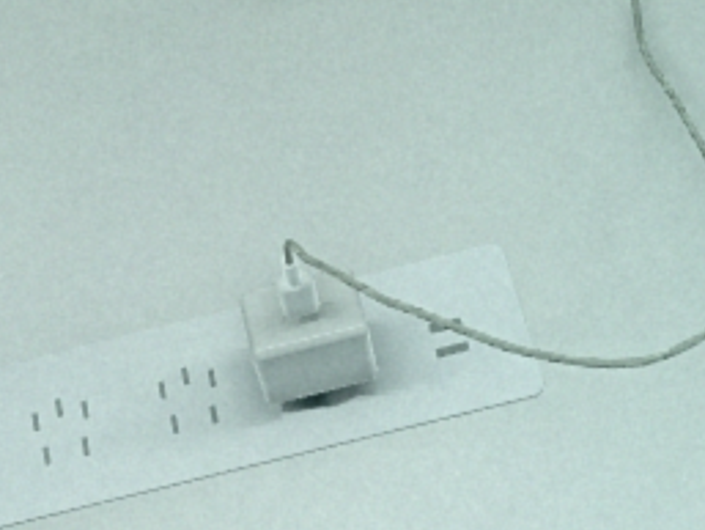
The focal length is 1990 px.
Is the separation between the white charger plug at (292, 336) and the camera under 40 centimetres? True or false?
False
Is the separation between the spot at (144, 113) and the camera under 40 centimetres? True or false?
False
Is the separation between the spot at (100, 210) and the camera under 100 centimetres? True or false?
True
Is the separation between the spot at (278, 215) and the camera under 30 centimetres? True or false?
False
Is the separation between the spot at (303, 127) and the camera under 130 centimetres? True or false?
True
Is the separation between the spot at (667, 218) and the camera under 100 centimetres? True or false?
True
Report the depth value at the spot at (462, 498). Measure in centimetres. Roughly is fine. Don't use digits.
Sixty centimetres
How far into the scene is the spot at (234, 75), counting from the camera (centimetres)? Roughly is fine. Don't use digits.
Sixty-nine centimetres
